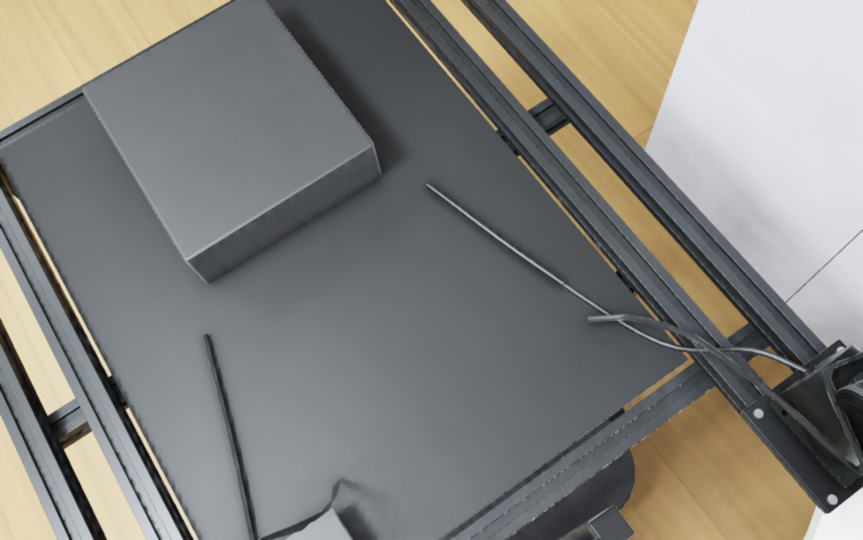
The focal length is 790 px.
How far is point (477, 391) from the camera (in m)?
0.798
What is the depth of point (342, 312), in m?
0.839
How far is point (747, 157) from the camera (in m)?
1.307
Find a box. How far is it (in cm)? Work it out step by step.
Position in the image: (224, 134)
Endpoints: (175, 35), (296, 229)
Apparent span = √((296 - 175)² + (229 - 35)²) = 229 px
True span ≈ 26.9 cm
Depth = focal length · true span / apparent span = 790 · 26.9 / 229 = 92.8 cm
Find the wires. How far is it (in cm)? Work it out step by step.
Position in the image: (477, 224)
Endpoints: (426, 185), (563, 284)
Apparent span = √((563 - 426)² + (284 - 185)²) = 169 px
True span ≈ 19.0 cm
Depth = focal length · true span / apparent span = 790 · 19.0 / 169 = 88.8 cm
